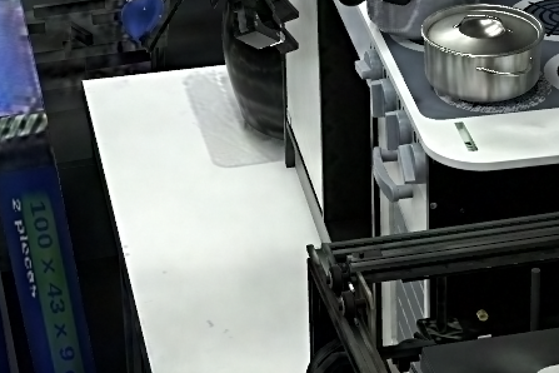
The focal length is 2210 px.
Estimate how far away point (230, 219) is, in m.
2.999
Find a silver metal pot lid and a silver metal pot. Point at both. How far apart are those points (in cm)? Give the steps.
Silver metal pot lid: pixel (525, 29), depth ~ 216.8 cm
Silver metal pot: pixel (444, 66), depth ~ 213.8 cm
Gap in the image plane ~ 9.1 cm
Depth gap = 216.8 - 213.8 = 3.0 cm
Total distance = sqrt(gap in the image plane**2 + depth gap**2) = sqrt(9.1**2 + 3.0**2) = 9.6 cm
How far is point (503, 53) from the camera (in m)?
2.112
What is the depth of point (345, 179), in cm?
279.6
